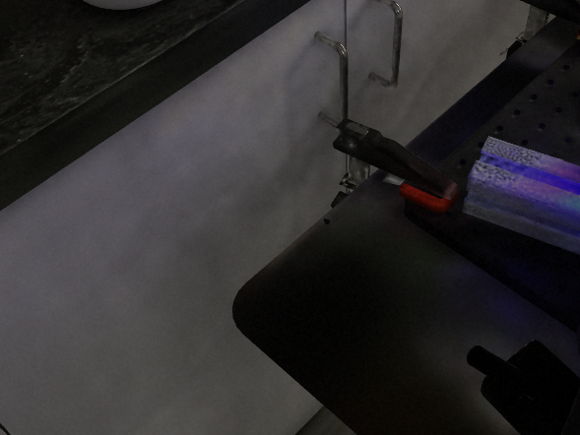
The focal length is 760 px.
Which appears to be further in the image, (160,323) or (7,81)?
(160,323)

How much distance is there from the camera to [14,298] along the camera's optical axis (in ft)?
1.92

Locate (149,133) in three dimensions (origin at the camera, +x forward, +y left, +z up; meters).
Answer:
(0.597, 0.110, 0.066)

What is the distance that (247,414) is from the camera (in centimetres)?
104.7

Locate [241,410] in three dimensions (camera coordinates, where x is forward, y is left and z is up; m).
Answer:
(1.024, 0.065, -0.261)

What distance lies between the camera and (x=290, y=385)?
1.11 metres

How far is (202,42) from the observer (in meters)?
0.57

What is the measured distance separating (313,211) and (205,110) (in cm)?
26.8

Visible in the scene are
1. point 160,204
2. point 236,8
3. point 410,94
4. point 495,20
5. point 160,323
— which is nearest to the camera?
point 236,8

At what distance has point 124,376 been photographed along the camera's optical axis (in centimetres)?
76.1

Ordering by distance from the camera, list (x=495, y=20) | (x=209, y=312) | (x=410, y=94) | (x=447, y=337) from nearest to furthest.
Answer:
1. (x=447, y=337)
2. (x=209, y=312)
3. (x=410, y=94)
4. (x=495, y=20)

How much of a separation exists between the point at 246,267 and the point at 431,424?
0.37 meters

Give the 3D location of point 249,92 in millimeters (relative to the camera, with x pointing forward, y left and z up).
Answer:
(662, 35, 110)

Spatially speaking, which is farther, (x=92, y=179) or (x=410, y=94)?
(x=410, y=94)

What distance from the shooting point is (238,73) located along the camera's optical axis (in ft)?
2.09

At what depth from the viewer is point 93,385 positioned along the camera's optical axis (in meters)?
0.73

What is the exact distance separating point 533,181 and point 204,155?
28.2 centimetres

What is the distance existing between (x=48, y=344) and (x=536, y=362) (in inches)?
15.74

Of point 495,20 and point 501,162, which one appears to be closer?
point 501,162

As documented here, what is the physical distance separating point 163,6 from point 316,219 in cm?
37.3

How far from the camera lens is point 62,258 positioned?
0.60 metres

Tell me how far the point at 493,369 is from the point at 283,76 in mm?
343

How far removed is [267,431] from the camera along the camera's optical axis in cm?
113.7
